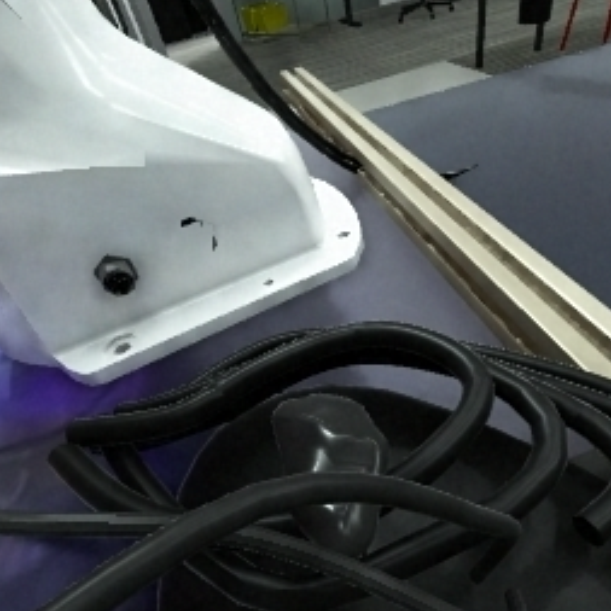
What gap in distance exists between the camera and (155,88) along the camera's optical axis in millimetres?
213

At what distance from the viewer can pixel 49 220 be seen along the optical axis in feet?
0.655

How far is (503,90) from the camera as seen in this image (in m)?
0.520

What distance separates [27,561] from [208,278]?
14.2 centimetres

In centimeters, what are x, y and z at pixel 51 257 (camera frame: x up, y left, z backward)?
(1.3, 10.4, -20.5)

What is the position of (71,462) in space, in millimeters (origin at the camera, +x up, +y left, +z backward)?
(-37, 50, -95)

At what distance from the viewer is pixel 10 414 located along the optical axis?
20.7 centimetres

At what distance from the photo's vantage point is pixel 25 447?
0.187 metres

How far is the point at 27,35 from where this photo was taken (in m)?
0.190

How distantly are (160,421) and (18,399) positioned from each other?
0.153m

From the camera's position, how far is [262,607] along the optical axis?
0.229 feet

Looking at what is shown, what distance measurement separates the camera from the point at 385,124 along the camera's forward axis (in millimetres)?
511

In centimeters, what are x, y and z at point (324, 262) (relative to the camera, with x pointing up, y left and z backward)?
(1.6, -1.4, -23.9)

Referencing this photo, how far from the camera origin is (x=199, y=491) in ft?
0.403

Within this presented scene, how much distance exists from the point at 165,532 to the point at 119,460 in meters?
0.089
